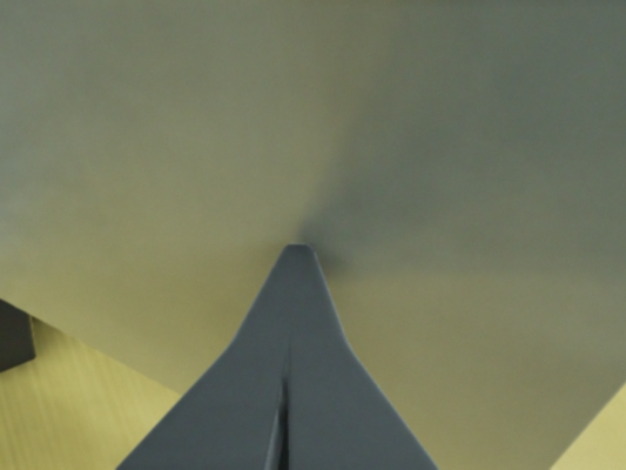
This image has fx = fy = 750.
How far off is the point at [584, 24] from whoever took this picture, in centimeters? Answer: roughly 6.8 cm
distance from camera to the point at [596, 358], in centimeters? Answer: roughly 11.0 cm
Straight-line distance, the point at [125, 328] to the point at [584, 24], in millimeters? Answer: roughly 179 mm
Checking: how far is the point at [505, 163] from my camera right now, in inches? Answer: roughly 3.4 in
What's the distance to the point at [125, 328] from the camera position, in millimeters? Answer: roughly 222 mm
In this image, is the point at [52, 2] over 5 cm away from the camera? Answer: yes
